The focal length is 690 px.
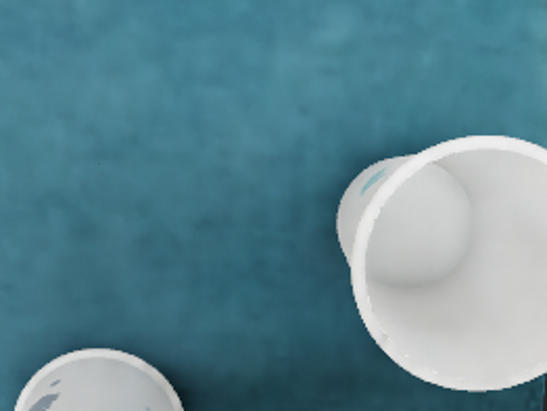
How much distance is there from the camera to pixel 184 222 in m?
0.28

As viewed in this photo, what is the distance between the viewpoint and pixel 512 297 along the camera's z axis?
24.1 cm

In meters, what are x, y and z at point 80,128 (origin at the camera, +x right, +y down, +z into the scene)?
(-0.079, -0.031, 0.271)

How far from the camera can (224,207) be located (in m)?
0.28

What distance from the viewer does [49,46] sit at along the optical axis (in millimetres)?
266

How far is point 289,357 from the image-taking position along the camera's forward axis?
289 millimetres

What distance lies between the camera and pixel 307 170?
281 mm

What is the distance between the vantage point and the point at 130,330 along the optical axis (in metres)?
0.28

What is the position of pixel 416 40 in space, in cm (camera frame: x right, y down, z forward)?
(5.5, -6.5, 27.8)

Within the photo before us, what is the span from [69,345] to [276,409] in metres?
0.09

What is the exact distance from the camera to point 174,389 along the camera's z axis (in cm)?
28.7

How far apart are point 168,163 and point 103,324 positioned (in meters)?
0.07

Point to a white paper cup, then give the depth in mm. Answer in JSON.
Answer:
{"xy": [535, 247], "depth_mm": 238}
